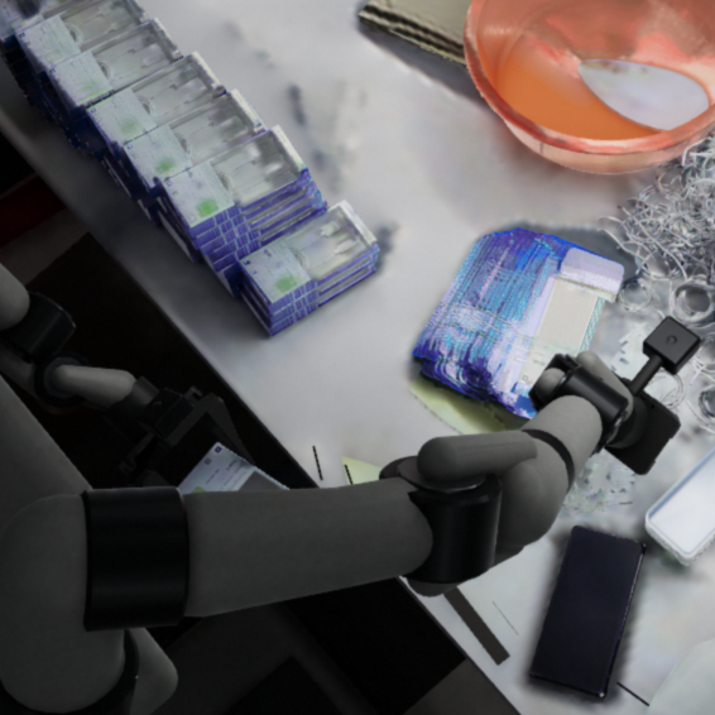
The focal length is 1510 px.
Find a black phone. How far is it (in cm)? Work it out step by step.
Pixel: (605, 600)
Edges: (566, 688), (612, 534)
Apparent span = √((612 − 566)² + (688 − 534)²) = 161 px
Physical span ≈ 16.3 cm
Distance from the camera = focal length × physical span ÷ apparent span = 1510 × 16.3 ÷ 161 = 152.9 cm
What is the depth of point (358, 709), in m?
1.977
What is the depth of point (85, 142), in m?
1.749
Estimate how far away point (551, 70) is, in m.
1.892
